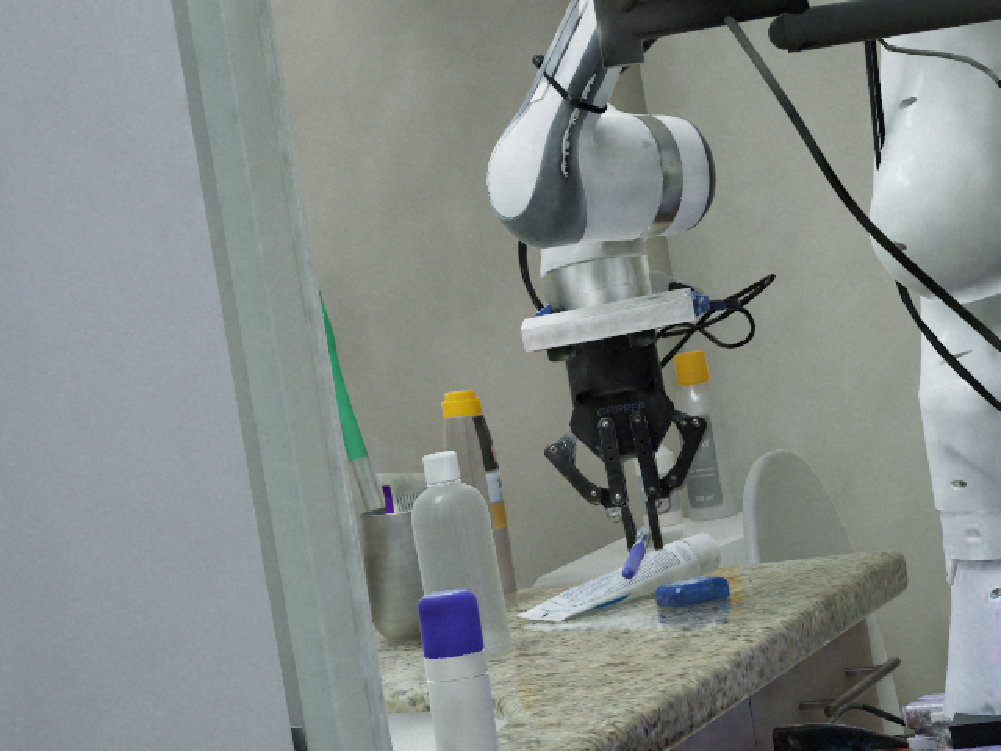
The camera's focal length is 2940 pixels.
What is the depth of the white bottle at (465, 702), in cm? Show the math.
True size ≈ 3.7 cm
Edges: (430, 708), (492, 699)
Apparent size = √((492 − 430)² + (708 − 699)²) = 63 px
Distance = focal length × true size / apparent size = 2940 × 3.7 / 63 = 172.7 cm
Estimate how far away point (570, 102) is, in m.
2.165
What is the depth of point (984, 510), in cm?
195.2
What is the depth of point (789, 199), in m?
3.746
